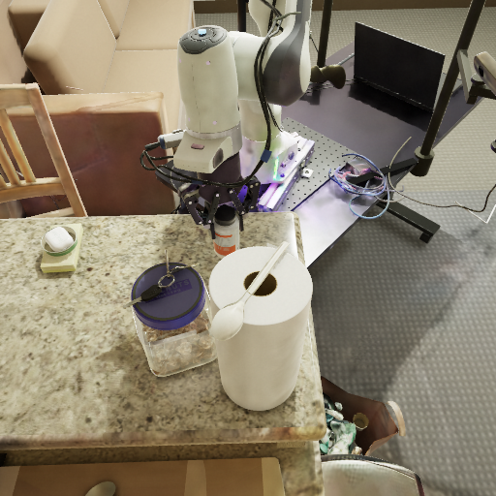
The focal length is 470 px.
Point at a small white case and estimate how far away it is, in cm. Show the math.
Position in the image: (59, 241)
Opposite edges: (50, 245), (67, 232)
Size in the image = sqrt((67 - 50)^2 + (245 - 232)^2) = 21 px
Actual size ≈ 4.2 cm
Depth = focal length * actual size / size in the image = 470 * 4.2 / 21 = 94.0 cm
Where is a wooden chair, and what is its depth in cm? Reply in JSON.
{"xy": [25, 189], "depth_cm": 150.0}
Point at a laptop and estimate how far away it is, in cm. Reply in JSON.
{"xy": [412, 75], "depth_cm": 163.5}
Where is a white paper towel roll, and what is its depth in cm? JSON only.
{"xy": [284, 312], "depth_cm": 58.7}
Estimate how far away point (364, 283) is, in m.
2.131
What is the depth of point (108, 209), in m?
2.192
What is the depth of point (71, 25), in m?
1.997
